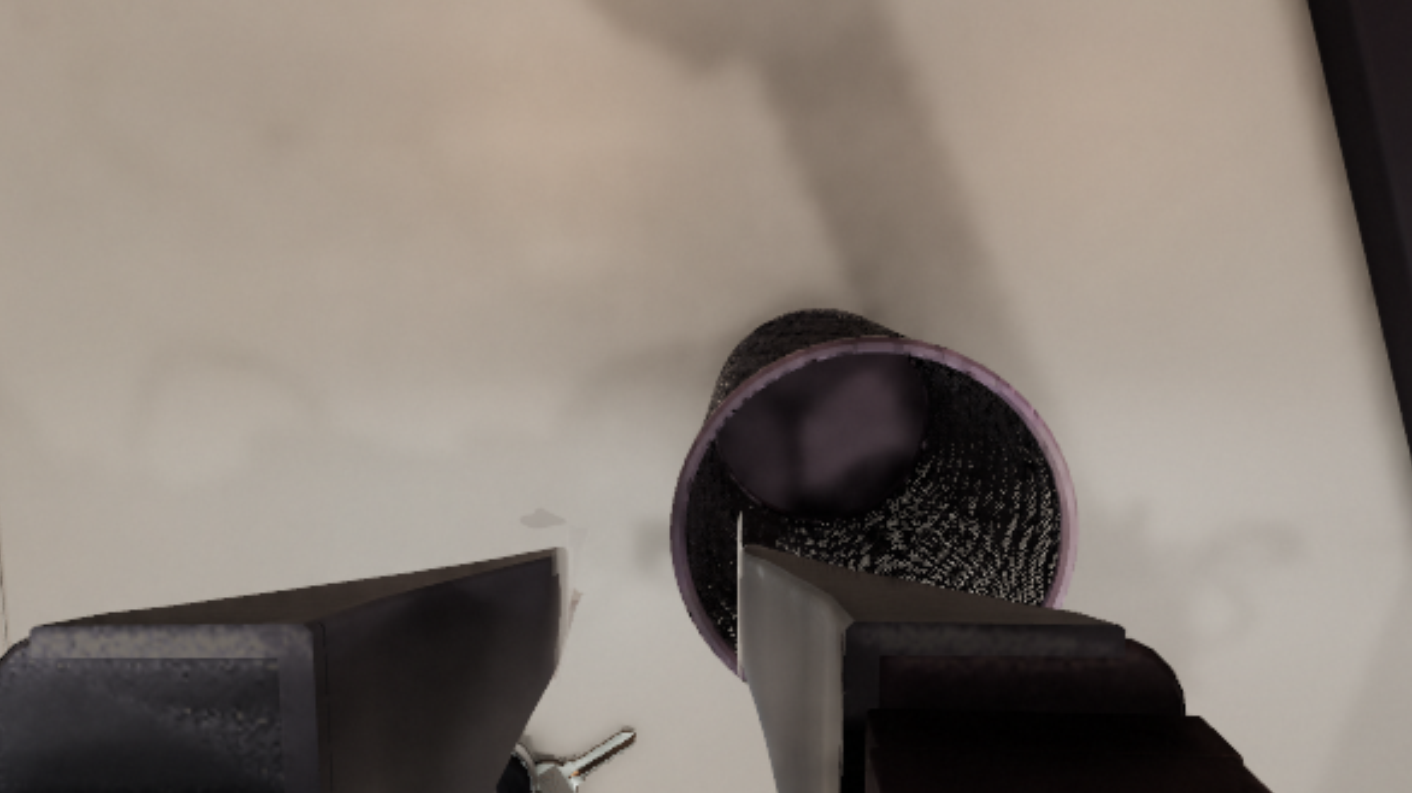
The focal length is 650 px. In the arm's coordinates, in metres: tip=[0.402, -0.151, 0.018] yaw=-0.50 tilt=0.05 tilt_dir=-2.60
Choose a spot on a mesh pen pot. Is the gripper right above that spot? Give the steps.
Mesh pen pot: at (769, 454)
Going straight down, the gripper lands at: (696, 408)
Gap right in the image ≈ 0.027 m
Gap up in the image ≈ -0.017 m
Image right, in the arm's axes = (cos(yaw), sin(yaw)) = (cos(-0.50), sin(-0.50)) = (0.878, -0.479)
Image up, in the arm's axes = (-sin(yaw), cos(yaw)) = (0.479, 0.878)
Move = gap right × image right + gap up × image up = 0.027 × (0.878, -0.479) + (-0.017) × (0.479, 0.878) = (0.016, -0.028) m
Target = tip + move = (0.402, -0.151) + (0.016, -0.028) = (0.418, -0.179) m
Length of the move = √(0.016² + (-0.028)²) = 0.032 m
Lined up (within 0.02 m)? 0.032 ≥ 0.02, so no
